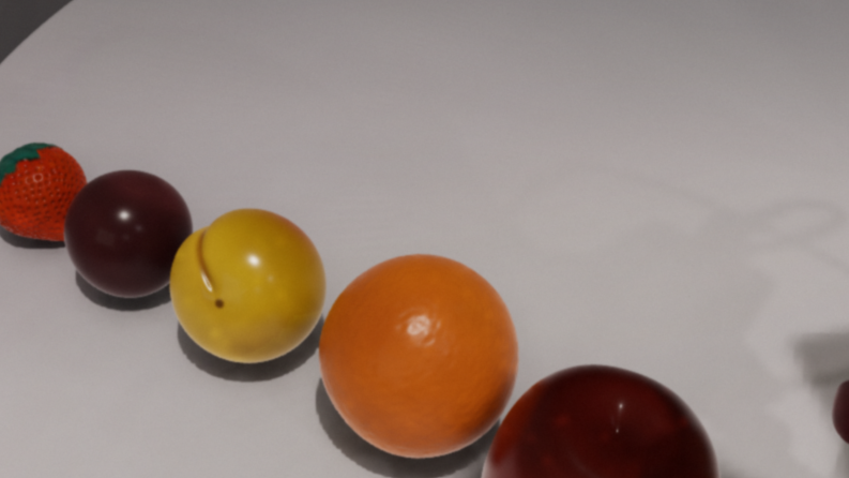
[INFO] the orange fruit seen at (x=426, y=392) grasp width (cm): 6.9
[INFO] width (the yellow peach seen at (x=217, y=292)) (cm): 5.9
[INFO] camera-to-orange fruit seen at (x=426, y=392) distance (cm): 28.6
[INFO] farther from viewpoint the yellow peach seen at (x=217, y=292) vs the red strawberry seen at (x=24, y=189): red strawberry
